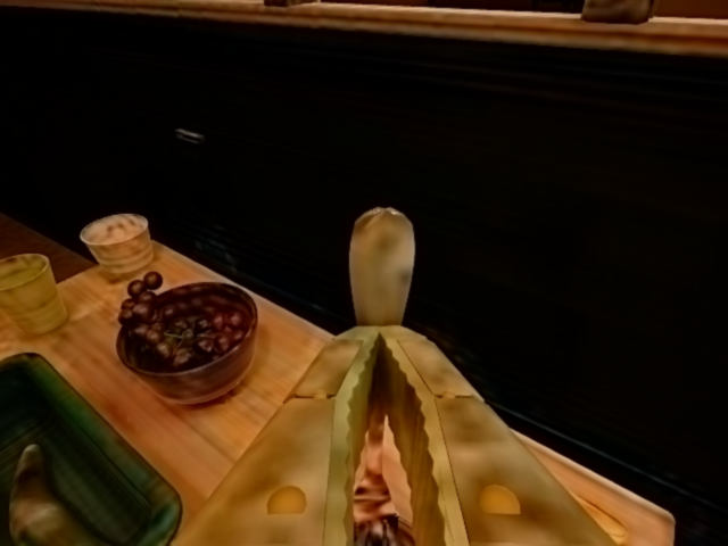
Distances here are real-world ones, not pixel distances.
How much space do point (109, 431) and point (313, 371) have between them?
12.53 inches

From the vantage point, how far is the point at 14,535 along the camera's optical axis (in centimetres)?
30.6

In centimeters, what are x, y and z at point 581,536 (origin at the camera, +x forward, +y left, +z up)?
(6.3, -3.4, -4.1)

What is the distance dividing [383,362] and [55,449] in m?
0.43

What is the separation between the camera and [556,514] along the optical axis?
0.07m

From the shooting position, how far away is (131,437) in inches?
15.97

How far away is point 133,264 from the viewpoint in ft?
2.04

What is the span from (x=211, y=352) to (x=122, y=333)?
0.09 metres

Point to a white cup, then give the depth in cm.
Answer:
[121, 232], 66.3 cm

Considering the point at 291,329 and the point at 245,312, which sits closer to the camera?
the point at 245,312

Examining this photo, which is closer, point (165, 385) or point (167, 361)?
point (165, 385)

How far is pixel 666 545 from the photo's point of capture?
329mm

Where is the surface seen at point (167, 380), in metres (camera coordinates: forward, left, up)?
(0.366, 0.181, -0.099)

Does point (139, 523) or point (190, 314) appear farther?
point (190, 314)

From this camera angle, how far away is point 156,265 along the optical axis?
0.64 m

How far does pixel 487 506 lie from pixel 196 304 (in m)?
0.47

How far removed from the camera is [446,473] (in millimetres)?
75

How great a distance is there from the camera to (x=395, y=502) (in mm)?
356

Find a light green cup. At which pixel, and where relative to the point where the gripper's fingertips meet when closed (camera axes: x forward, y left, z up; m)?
(33,287), offset (0.336, 0.403, 0.009)
